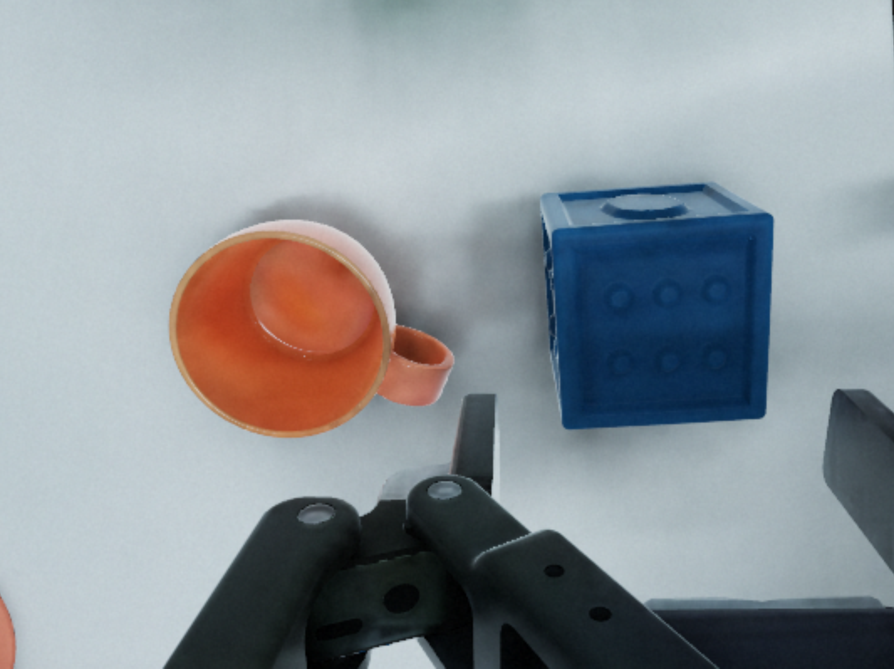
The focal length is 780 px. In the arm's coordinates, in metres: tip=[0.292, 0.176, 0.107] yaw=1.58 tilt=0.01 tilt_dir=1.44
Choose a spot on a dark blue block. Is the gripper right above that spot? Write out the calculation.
Dark blue block: at (688, 279)
Where the gripper would land: (632, 362)
Gap right in the image ≈ 0.013 m
Gap up in the image ≈ 0.022 m
Image right, in the arm's axes = (cos(yaw), sin(yaw)) = (cos(1.58), sin(1.58)) = (-0.009, 1.000)
Image up, in the arm's axes = (-sin(yaw), cos(yaw)) = (-1.000, -0.009)
Move = gap right · image right + gap up · image up = 0.013 · (-0.009, 1.000) + 0.022 · (-1.000, -0.009) = (-0.022, 0.013) m
Goal = tip + move = (0.292, 0.176) + (-0.022, 0.013) = (0.270, 0.189) m
Distance to move = √((-0.022)² + 0.013²) = 0.026 m
Lined up (within 0.02 m)? 0.026 ≥ 0.02, so no
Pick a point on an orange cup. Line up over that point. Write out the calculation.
Orange cup: at (291, 287)
Where the gripper would land: (632, 362)
Gap right in the image ≈ -0.099 m
Gap up in the image ≈ 0.008 m
Image right, in the arm's axes = (cos(yaw), sin(yaw)) = (cos(1.58), sin(1.58)) = (-0.009, 1.000)
Image up, in the arm's axes = (-sin(yaw), cos(yaw)) = (-1.000, -0.009)
Move = gap right · image right + gap up · image up = -0.099 · (-0.009, 1.000) + 0.008 · (-1.000, -0.009) = (-0.007, -0.099) m
Goal = tip + move = (0.292, 0.176) + (-0.007, -0.099) = (0.285, 0.077) m
Distance to move = √((-0.007)² + (-0.099)²) = 0.099 m
Lined up already (within 0.02 m)? 0.099 ≥ 0.02, so no
